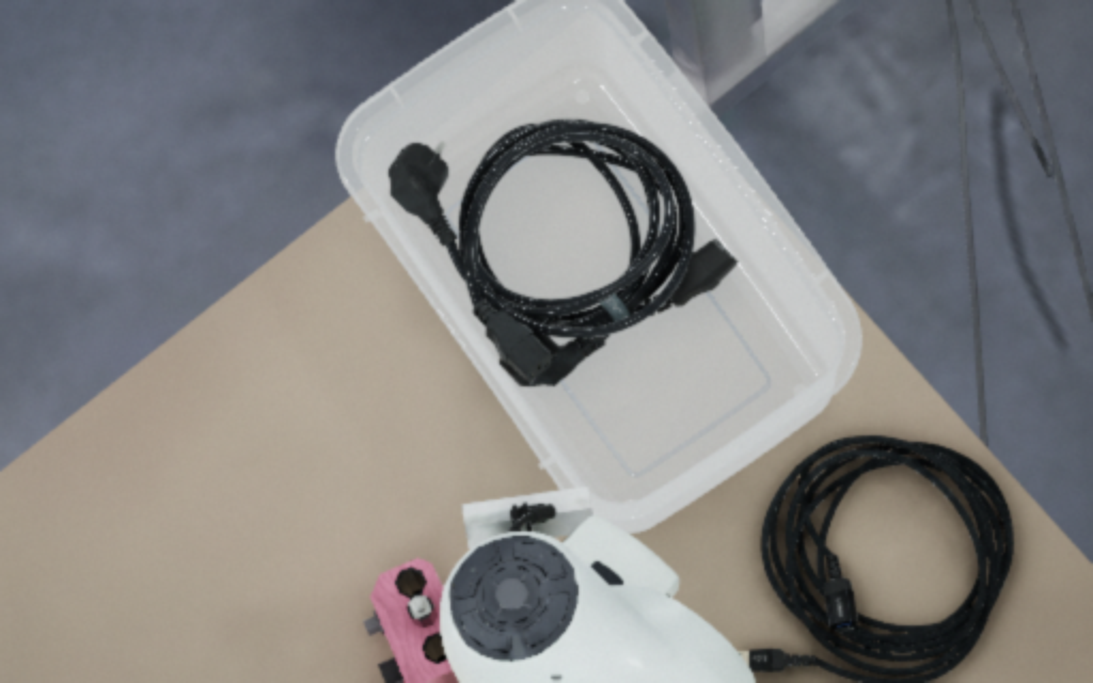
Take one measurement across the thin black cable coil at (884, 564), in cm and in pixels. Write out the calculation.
Physical span ≈ 15.6 cm
Endpoints: (760, 542), (1002, 586)
Apparent span = √((1002 - 760)² + (586 - 542)²) = 246 px
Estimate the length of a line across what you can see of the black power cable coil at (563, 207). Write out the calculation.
Physical span ≈ 16.0 cm
Endpoints: (461, 276), (656, 145)
Apparent span = √((656 - 461)² + (276 - 145)²) = 235 px
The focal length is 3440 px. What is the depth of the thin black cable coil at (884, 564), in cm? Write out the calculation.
Distance = focal length · physical span / apparent span = 3440 · 15.6 / 246 = 218.1 cm
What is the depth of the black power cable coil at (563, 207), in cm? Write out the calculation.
Distance = focal length · physical span / apparent span = 3440 · 16.0 / 235 = 234.2 cm
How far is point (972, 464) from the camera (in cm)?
220.8
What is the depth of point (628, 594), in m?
1.818
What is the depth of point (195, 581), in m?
2.235
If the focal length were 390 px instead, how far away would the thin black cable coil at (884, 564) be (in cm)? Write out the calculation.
Distance = focal length · physical span / apparent span = 390 · 15.6 / 246 = 24.7 cm
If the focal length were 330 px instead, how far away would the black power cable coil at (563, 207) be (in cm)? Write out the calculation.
Distance = focal length · physical span / apparent span = 330 · 16.0 / 235 = 22.5 cm
